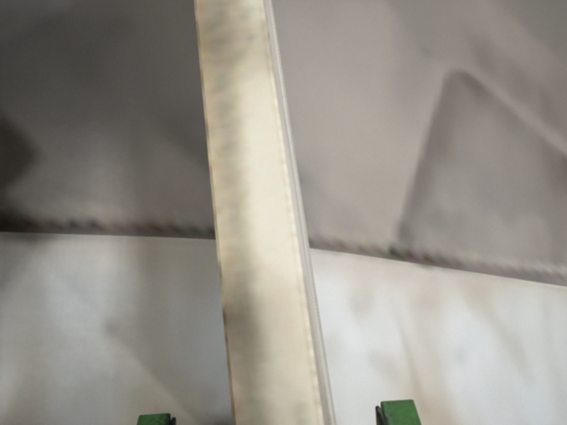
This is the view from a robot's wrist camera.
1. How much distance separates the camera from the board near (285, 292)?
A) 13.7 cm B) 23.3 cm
A
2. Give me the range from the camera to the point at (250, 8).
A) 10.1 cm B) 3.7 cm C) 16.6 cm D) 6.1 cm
C
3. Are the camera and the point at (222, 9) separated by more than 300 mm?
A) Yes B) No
B
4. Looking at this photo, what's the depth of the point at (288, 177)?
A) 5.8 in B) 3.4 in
A
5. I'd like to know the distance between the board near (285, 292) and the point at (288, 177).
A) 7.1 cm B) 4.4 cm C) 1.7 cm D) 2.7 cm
D
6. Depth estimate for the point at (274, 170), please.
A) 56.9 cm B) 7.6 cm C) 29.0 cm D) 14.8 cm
D
